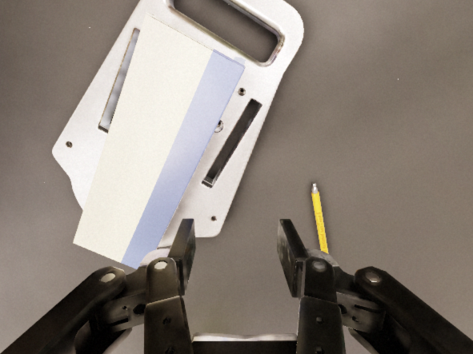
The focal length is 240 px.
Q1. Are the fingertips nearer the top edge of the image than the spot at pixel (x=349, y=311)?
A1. yes

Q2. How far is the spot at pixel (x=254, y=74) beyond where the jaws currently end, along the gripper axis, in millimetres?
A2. around 85 mm

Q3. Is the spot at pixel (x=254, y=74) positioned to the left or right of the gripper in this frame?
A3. right

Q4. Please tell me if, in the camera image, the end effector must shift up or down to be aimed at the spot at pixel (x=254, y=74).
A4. up

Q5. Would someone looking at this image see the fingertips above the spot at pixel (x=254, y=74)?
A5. no

